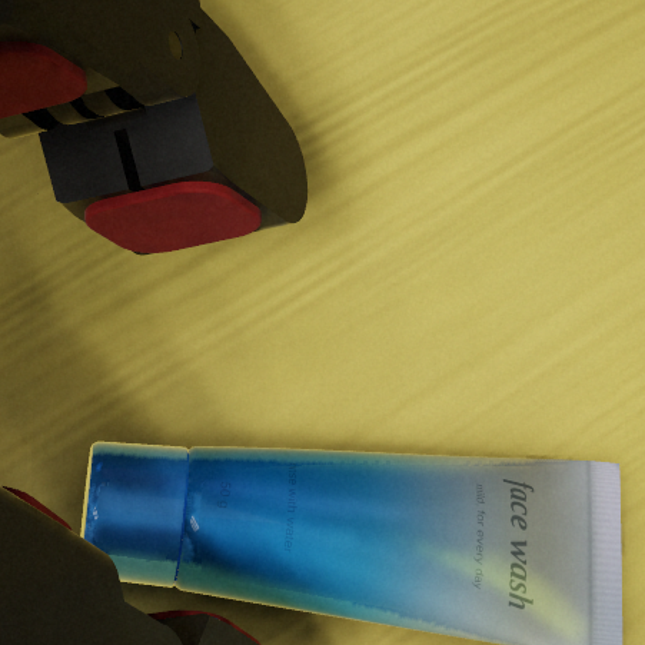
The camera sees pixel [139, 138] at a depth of 18.8 inches.
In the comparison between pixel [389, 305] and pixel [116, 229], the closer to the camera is pixel [116, 229].
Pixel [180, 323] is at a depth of 22.3 inches.
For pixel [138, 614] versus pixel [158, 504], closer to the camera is pixel [138, 614].
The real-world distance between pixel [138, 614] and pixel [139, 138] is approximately 4.5 inches.
